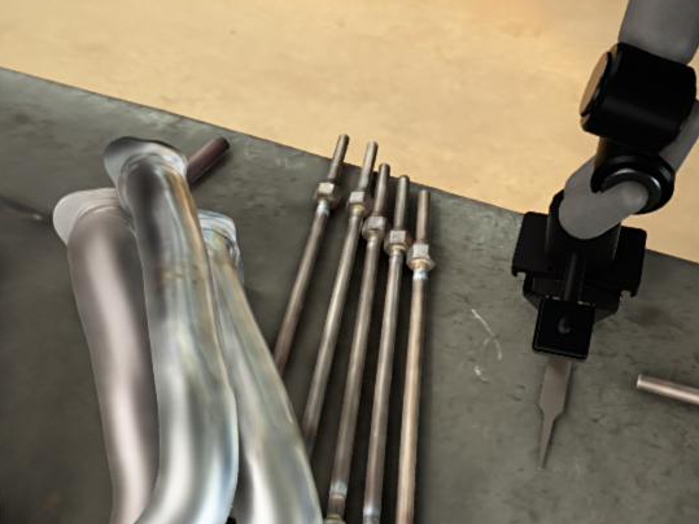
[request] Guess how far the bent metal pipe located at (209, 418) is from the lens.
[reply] 612 millimetres
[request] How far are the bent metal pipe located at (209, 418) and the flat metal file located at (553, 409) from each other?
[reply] 304 millimetres
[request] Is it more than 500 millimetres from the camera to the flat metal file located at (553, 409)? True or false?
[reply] true
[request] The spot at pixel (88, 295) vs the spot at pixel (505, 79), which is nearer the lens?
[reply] the spot at pixel (88, 295)
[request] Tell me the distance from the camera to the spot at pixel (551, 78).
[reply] 2488 millimetres
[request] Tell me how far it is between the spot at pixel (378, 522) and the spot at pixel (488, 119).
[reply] 1836 millimetres
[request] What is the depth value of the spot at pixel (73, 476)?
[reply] 751 millimetres
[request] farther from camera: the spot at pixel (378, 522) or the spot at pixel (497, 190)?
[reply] the spot at pixel (497, 190)
